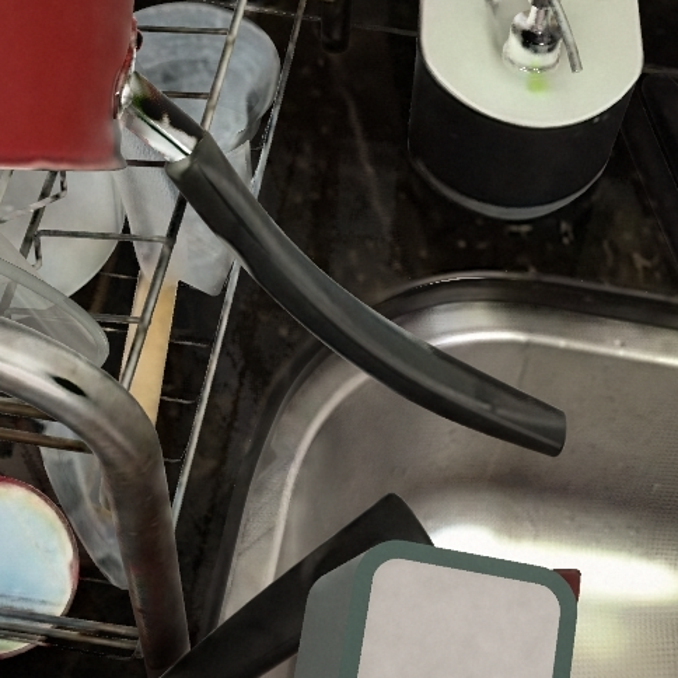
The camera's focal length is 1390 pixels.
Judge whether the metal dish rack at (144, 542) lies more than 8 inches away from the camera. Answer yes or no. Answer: Yes.
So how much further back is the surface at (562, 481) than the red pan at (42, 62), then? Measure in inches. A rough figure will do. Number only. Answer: 17
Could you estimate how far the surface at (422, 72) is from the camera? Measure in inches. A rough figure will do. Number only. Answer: 25
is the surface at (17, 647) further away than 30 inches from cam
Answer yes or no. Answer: No.
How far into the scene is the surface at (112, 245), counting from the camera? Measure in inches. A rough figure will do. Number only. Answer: 25
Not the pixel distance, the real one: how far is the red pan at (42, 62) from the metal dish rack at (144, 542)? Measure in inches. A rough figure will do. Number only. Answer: 5
